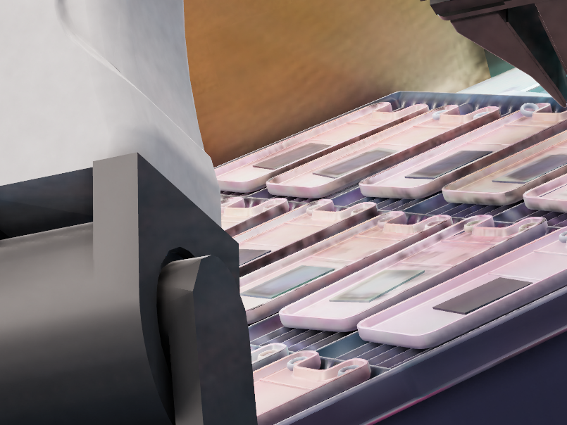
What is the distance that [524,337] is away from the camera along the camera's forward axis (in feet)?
3.384

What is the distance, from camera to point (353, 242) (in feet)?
3.904

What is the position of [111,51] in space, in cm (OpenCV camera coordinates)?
(-4.3, -4.0, 76.0)

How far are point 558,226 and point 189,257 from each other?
1.324ft

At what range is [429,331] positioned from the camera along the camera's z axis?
1.047m

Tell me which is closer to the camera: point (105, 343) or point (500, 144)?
point (105, 343)

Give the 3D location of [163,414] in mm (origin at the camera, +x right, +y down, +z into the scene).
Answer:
(-28, 48, 727)

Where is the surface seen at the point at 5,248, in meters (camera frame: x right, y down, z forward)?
(-0.068, 0.009, 0.753)

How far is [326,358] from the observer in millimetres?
1048

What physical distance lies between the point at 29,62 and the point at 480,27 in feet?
1.612

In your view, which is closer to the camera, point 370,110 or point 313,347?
point 313,347

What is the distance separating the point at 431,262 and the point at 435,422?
0.371 ft

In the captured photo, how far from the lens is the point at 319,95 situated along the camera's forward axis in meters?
1.416

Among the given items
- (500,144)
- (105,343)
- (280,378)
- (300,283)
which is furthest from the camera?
(500,144)

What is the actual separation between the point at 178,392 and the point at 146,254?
0.034 metres

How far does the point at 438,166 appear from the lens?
1.268 m

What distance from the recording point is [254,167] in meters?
1.362

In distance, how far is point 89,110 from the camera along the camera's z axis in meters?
0.752

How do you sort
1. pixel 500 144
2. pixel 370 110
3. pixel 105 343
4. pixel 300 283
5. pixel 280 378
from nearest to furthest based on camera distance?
1. pixel 105 343
2. pixel 280 378
3. pixel 300 283
4. pixel 500 144
5. pixel 370 110

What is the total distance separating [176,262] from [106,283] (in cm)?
2.6

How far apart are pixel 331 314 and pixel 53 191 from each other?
0.352 metres

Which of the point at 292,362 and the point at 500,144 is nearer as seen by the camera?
the point at 292,362

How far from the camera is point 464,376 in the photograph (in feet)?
3.337
